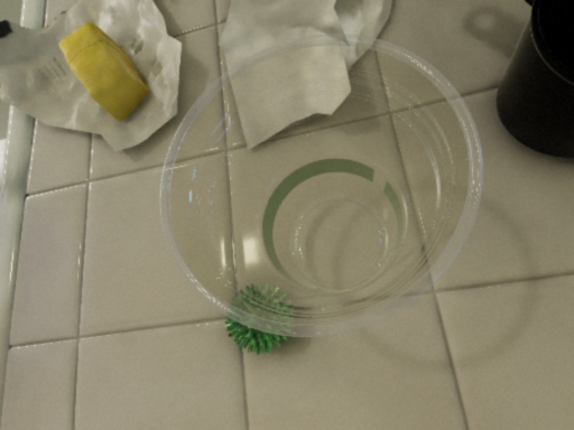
How far into the scene is the yellow butter near (126,85), counting from the camera?
A) 3.6 inches B) 5.9 inches C) 9.6 inches
C
Which of point (539,169) or point (556,112) is the shorter distance from the camera?
A) point (556,112) B) point (539,169)
A
Depth check: is the clear cup near (243,211) in front of point (29,414) from the camera's point of view?
A) Yes B) No
A
Checking: how far is point (559,92) from my camera right now?
A) 5.7 inches B) 3.0 inches C) 10.8 inches D) 20.3 inches
A
When you look at this picture and think about how far things are from the camera, which would you say is nearer, point (75,286) or point (380,427)?
A) point (380,427) B) point (75,286)
A
Distance of point (223,339) from the lens?
A) 8.0 inches B) 4.2 inches
A
